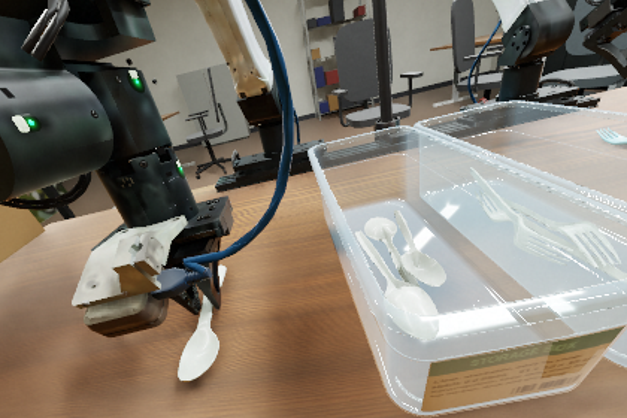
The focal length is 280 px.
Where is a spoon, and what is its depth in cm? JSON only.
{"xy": [196, 357], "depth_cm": 23.9}
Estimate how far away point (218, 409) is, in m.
0.200
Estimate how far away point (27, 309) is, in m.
0.368
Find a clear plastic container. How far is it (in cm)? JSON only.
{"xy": [556, 288], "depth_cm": 17.6}
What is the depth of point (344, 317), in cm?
24.7
